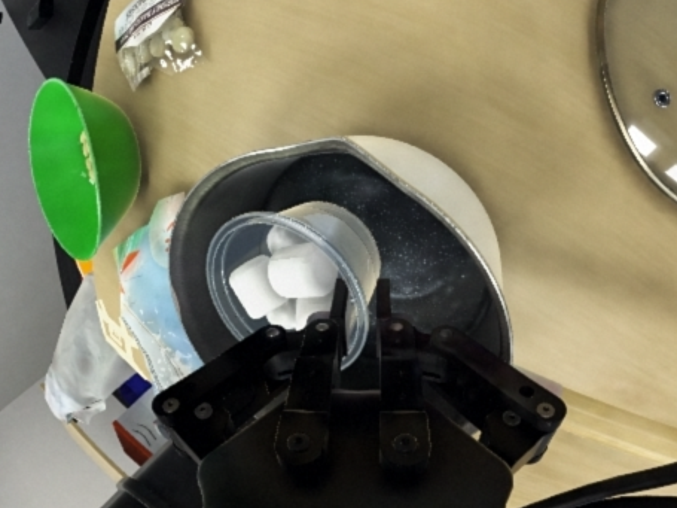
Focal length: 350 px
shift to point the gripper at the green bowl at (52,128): left 302 millimeters, up 103 millimeters
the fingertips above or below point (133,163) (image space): below
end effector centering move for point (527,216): right 89 millimeters, up 35 millimeters
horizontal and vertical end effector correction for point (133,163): left 187 millimeters, up 60 millimeters
